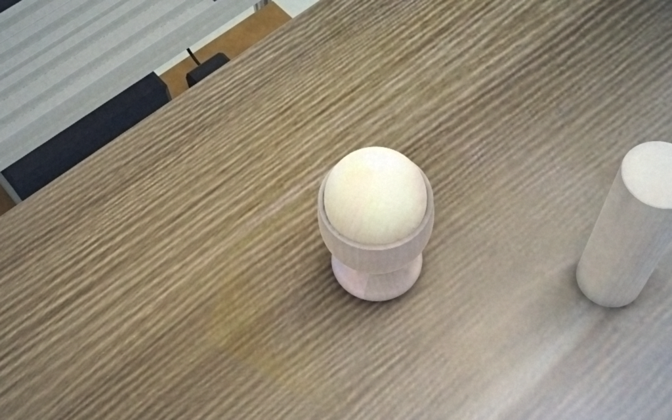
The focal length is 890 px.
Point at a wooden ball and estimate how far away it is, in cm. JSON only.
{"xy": [389, 201], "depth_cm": 34.5}
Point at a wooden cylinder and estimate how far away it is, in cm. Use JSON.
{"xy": [648, 170], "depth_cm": 32.8}
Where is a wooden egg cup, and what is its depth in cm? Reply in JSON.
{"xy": [363, 277], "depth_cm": 40.3}
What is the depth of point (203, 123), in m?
0.461
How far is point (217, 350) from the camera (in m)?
0.399
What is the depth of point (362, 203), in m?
0.345
